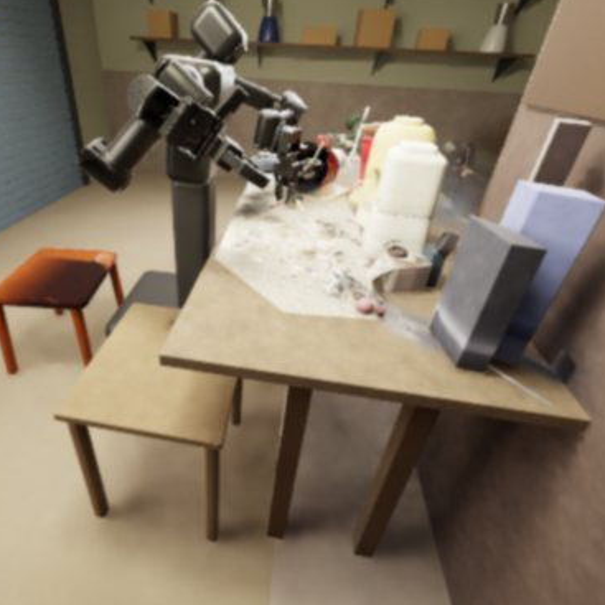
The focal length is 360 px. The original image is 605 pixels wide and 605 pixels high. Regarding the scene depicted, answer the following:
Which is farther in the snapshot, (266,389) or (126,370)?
(266,389)

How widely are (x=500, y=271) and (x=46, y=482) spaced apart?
1.383 meters

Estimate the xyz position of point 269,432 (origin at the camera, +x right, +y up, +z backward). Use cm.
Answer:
(-15.5, -45.8, -140.7)

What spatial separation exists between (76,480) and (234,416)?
1.800 ft

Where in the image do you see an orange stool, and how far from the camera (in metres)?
[60,282], 1.272 metres

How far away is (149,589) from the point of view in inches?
38.90

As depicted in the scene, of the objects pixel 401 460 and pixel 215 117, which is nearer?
pixel 215 117

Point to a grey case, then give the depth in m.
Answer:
(488, 292), 0.647 m

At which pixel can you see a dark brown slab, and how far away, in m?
[548,167], 0.659 m

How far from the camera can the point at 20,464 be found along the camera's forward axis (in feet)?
3.706

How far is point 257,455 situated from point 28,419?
862 millimetres

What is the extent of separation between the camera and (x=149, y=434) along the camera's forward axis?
2.617ft

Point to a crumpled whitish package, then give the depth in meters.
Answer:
(401,272), 0.892 meters

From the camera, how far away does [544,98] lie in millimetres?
814

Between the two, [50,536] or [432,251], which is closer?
[432,251]

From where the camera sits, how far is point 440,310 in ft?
2.566

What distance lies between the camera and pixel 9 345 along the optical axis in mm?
1292

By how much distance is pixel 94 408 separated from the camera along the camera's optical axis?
808mm

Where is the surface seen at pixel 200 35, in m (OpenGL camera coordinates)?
(-0.306, 0.786, -0.895)

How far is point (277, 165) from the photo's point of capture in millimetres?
1194

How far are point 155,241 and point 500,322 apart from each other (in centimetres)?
230.5
